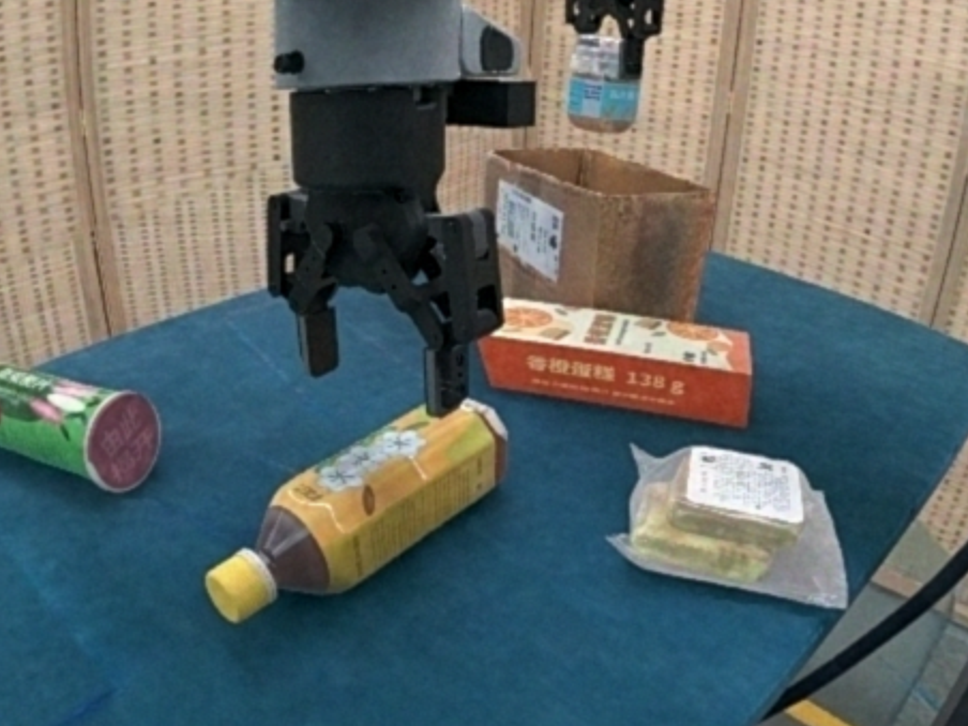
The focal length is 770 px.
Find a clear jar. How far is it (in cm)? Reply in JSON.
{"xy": [613, 114], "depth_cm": 67.1}
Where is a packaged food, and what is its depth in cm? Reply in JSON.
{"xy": [799, 555], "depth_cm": 42.4}
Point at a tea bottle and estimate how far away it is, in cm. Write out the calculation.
Location: (392, 510)
Endpoints: (346, 450), (409, 545)
Size in the image = √((409 - 346)² + (545 - 450)²) = 114 px
Physical size ≈ 6.6 cm
Distance = focal length · physical size / size in the image = 770 · 6.6 / 114 = 44.6 cm
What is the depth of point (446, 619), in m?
0.408
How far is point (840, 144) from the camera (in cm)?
126.0
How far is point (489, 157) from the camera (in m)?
0.763
